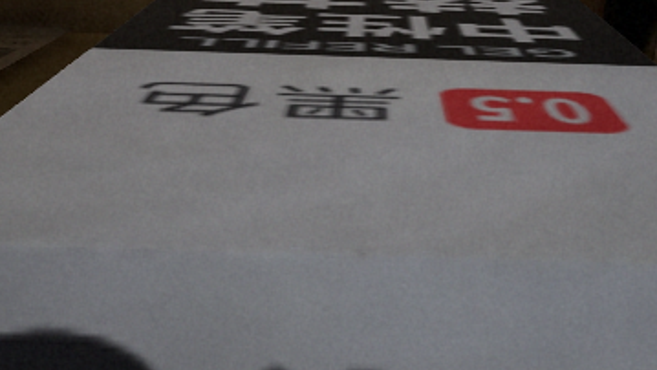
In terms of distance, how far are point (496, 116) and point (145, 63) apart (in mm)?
32

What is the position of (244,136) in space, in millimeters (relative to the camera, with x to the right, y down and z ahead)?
(-6, -3, 59)

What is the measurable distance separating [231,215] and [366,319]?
0.40 inches

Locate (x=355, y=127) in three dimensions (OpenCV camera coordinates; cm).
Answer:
(0.2, -0.4, 6.1)

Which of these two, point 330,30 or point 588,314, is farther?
point 330,30

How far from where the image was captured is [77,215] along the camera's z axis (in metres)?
0.046

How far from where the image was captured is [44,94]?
2.63 inches

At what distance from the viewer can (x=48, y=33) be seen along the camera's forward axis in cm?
28.2

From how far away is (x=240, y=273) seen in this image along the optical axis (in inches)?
1.68

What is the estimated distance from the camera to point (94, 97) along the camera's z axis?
0.217 ft

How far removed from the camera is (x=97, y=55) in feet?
0.256

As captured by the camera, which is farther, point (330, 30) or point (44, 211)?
point (330, 30)

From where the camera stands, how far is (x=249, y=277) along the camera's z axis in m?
0.043

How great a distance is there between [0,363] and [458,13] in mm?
72

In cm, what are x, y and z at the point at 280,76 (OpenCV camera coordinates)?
(-0.4, -0.9, 7.3)

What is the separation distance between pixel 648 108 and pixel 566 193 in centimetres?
2.1

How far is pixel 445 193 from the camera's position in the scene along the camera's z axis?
0.163 ft

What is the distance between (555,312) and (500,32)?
5.5cm

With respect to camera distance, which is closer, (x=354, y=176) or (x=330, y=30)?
(x=354, y=176)

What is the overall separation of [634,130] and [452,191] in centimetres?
1.9

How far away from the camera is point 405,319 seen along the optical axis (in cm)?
4.1
